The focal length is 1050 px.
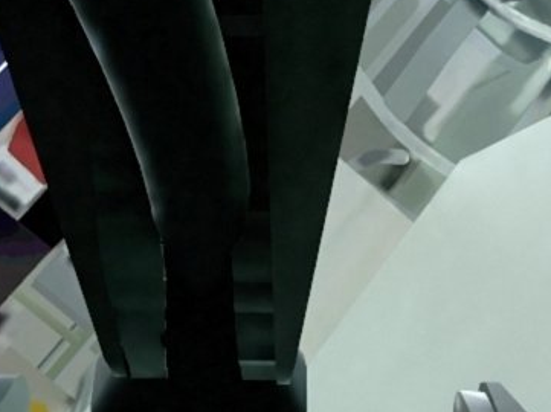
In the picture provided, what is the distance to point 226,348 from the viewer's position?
0.06 m

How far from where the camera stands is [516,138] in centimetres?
75.6

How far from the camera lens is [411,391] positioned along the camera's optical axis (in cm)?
55.7

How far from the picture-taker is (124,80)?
4.4cm

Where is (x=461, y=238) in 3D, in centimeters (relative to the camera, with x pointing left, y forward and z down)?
(-12.2, 68.6, 2.1)

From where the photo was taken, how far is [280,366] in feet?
0.20

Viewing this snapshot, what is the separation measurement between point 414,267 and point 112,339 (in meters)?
0.68

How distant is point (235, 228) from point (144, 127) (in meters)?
0.01

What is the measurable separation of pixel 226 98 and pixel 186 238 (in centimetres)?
1.1

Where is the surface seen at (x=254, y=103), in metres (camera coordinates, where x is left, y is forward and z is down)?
(0.001, 0.053, -0.005)

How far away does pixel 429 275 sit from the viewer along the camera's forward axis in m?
0.69

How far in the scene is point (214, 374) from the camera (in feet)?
0.20

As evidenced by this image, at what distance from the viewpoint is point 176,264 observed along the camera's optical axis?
0.191 feet

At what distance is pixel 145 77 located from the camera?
4.3 cm

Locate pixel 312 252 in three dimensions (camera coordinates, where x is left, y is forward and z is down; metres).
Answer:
(-0.002, 0.057, 0.003)
